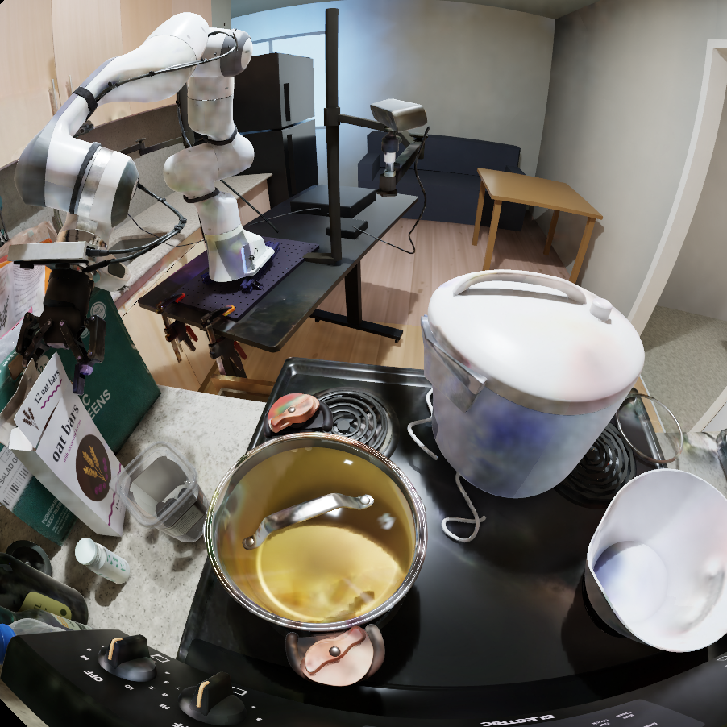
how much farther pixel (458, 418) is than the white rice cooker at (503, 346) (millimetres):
79
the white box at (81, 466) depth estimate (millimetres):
385
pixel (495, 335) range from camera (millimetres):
354
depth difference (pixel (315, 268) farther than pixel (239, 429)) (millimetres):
437
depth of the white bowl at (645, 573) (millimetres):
341
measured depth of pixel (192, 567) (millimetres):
445
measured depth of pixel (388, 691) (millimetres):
291
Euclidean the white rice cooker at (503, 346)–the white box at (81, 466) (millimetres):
576
